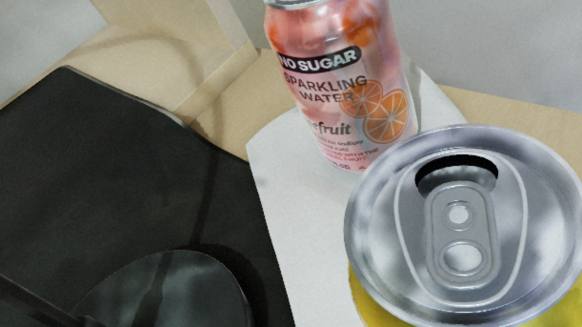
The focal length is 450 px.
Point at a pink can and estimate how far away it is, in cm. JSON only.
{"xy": [331, 0], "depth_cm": 19.9}
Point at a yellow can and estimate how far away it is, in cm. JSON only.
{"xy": [493, 206], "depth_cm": 10.2}
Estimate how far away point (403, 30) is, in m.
0.774
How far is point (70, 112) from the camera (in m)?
0.406
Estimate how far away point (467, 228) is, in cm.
10.1
